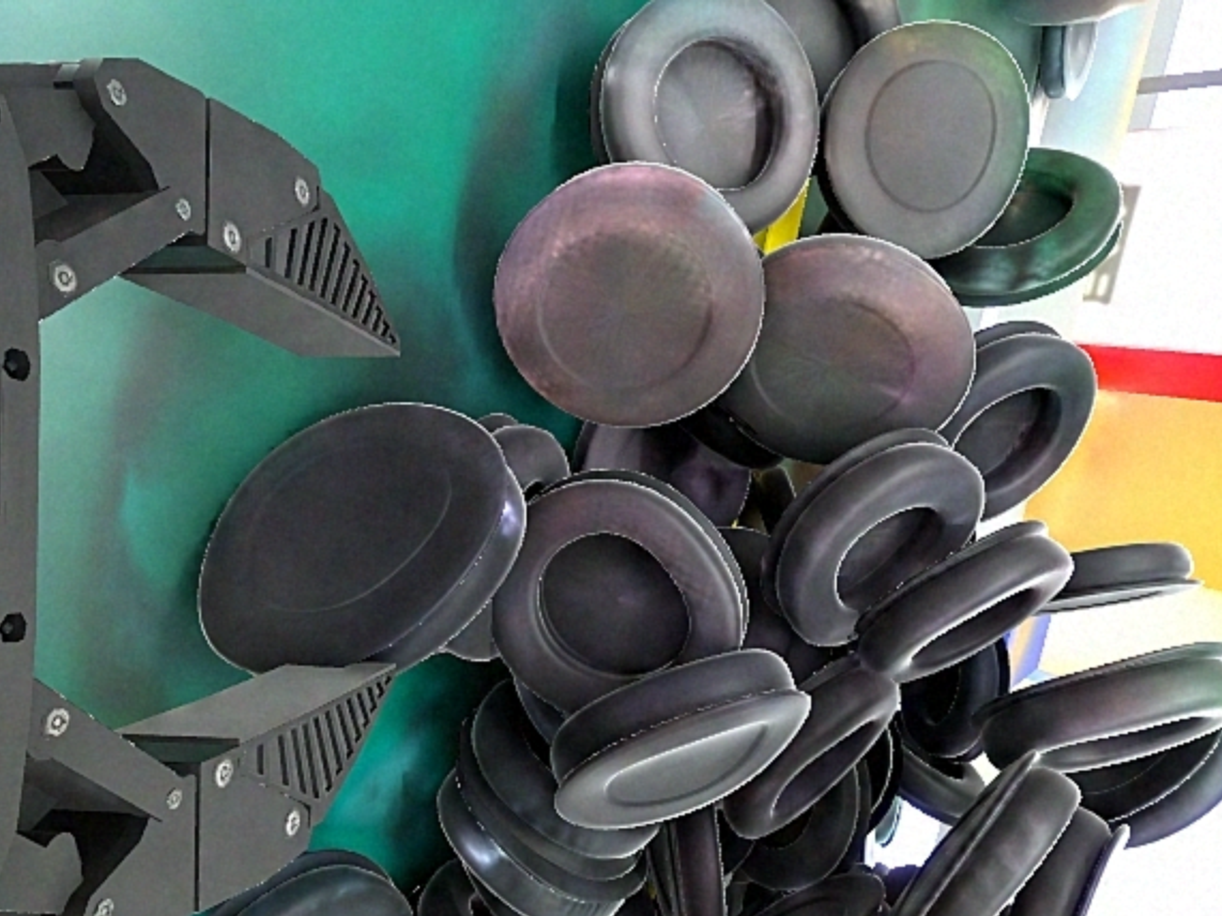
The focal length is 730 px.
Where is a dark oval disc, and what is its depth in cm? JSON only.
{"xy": [369, 559], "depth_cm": 20.1}
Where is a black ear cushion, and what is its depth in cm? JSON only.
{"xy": [1006, 825], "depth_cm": 22.9}
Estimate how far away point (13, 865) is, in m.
0.088
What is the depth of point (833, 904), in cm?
31.4
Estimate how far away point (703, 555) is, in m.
0.240
